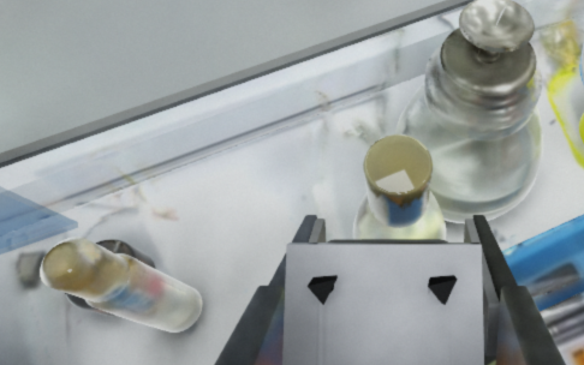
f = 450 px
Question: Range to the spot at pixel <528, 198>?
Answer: It's about 21cm away.

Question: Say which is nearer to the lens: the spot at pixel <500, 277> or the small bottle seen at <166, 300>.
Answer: The spot at pixel <500, 277> is closest.

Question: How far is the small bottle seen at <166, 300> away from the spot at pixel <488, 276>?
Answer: About 12cm apart.

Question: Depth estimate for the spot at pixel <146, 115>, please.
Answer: Looks like 25cm.

